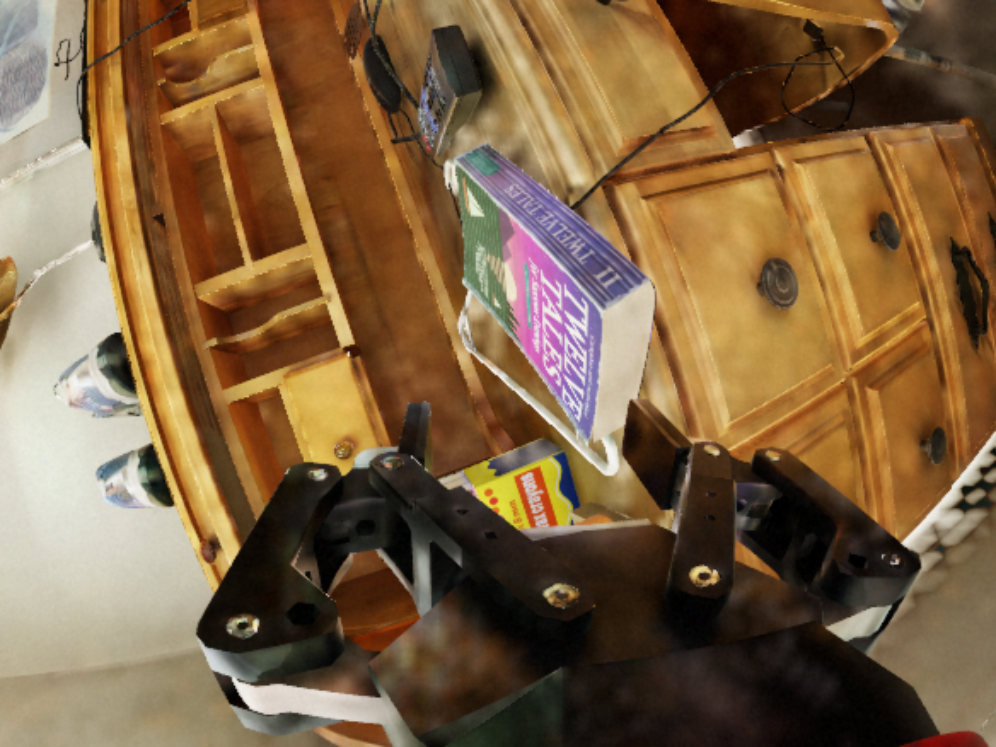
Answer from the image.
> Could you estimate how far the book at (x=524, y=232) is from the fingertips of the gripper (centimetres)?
11.4
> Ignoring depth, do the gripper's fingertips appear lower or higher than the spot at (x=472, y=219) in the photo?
lower
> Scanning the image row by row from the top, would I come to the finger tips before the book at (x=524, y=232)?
no
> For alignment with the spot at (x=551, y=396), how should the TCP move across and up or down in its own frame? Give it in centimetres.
right by 6.5 / down by 8.5
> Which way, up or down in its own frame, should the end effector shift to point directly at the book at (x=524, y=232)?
up
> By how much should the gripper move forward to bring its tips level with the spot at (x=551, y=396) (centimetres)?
21.8
